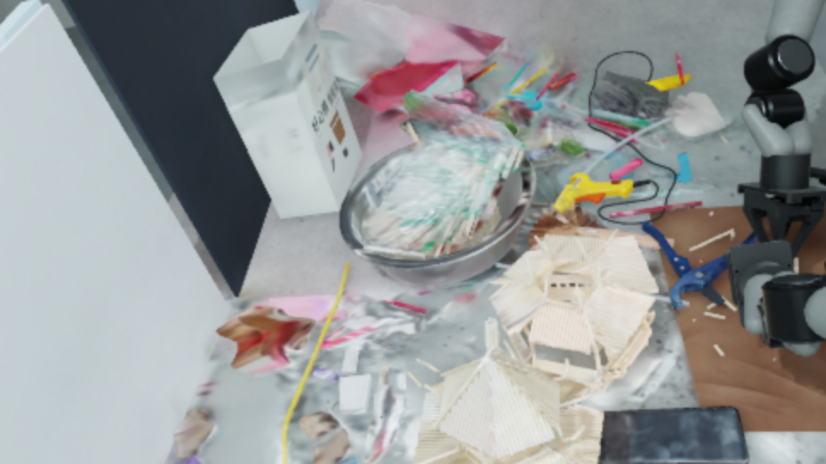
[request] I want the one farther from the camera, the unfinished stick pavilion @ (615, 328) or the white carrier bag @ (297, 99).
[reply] the white carrier bag
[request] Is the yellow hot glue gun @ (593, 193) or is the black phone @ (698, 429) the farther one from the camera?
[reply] the yellow hot glue gun
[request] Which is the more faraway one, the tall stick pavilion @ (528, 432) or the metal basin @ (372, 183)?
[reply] the metal basin
